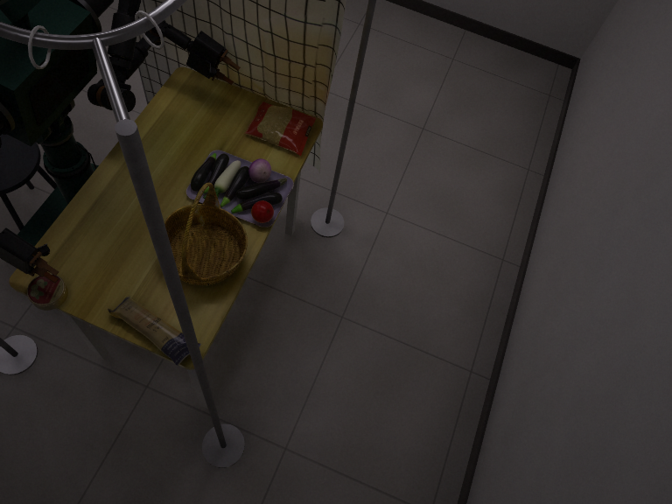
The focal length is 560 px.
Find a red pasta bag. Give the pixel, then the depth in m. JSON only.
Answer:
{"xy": [281, 131], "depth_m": 1.931}

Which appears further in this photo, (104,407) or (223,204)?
(104,407)

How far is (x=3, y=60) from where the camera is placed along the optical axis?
1365 mm

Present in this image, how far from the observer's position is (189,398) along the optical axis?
223.1cm

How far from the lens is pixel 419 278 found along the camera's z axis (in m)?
2.61

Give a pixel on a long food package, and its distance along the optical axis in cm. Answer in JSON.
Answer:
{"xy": [129, 312], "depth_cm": 155.3}

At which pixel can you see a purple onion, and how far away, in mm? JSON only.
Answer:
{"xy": [257, 174], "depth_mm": 1813}

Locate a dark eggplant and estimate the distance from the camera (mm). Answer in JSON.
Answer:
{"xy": [201, 178], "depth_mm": 1797}

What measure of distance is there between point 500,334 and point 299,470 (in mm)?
1058

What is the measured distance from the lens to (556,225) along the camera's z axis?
2414 mm

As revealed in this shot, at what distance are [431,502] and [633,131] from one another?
5.043 feet

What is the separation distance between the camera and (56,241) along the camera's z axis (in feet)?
5.51

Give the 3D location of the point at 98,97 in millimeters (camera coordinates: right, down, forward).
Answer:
(-716, -465, 1702)

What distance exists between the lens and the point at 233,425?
7.186ft

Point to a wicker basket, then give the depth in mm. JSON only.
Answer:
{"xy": [223, 241], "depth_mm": 1733}

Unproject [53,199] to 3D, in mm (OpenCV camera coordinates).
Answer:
(-1150, -212, 2302)

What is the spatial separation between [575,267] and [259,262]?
131.6 centimetres

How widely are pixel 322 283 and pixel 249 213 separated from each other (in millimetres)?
812

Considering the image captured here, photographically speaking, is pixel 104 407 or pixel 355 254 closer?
pixel 104 407

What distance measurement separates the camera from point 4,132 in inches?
57.02

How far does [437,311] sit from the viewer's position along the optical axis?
254.1 centimetres
